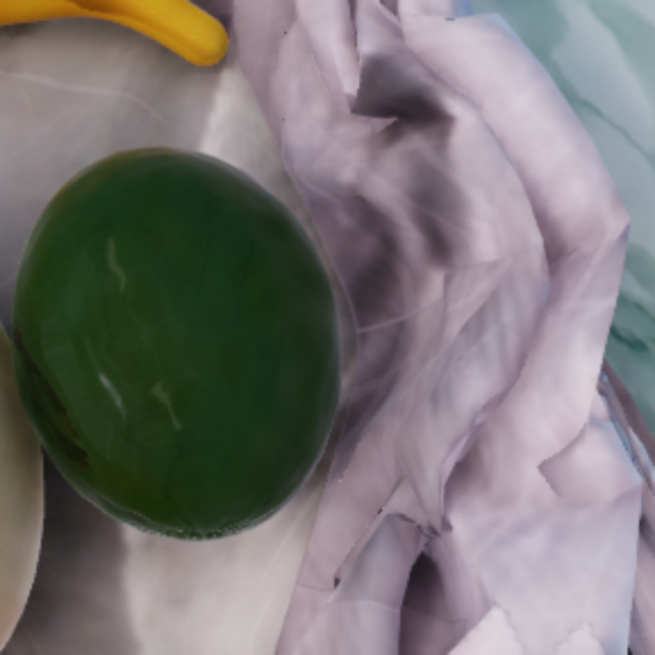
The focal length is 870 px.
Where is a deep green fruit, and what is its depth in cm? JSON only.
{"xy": [171, 305], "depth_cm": 13.0}
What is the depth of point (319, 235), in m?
0.199
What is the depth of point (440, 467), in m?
0.145
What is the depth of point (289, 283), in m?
0.144
